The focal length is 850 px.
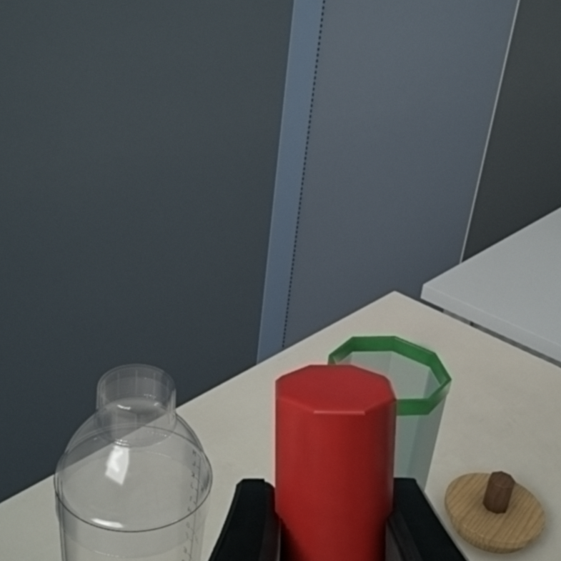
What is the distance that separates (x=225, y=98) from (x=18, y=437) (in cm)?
55.0

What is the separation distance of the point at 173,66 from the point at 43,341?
1.322 feet

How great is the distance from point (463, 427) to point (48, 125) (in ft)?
1.925

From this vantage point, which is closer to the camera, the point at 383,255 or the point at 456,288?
the point at 456,288

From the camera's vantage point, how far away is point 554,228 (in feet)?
4.176

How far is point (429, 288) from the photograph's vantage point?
1.065 m

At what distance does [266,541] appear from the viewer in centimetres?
12.4

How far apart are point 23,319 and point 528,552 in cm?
69.1

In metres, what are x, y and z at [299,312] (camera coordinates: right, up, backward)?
(0.034, -0.056, -1.493)

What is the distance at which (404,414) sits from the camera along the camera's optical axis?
1.824 ft

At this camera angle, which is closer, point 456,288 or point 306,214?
point 456,288

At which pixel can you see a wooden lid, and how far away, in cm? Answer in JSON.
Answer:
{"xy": [474, 502], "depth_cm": 71.7}

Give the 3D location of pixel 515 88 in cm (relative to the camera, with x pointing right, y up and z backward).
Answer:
(45.6, 37.2, -166.1)

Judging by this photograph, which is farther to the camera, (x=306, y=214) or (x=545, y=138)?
(x=545, y=138)

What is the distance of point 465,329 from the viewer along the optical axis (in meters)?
1.015

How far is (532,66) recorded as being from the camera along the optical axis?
166.7 centimetres

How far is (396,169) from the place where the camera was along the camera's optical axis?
151.0 cm

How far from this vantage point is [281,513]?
0.428ft
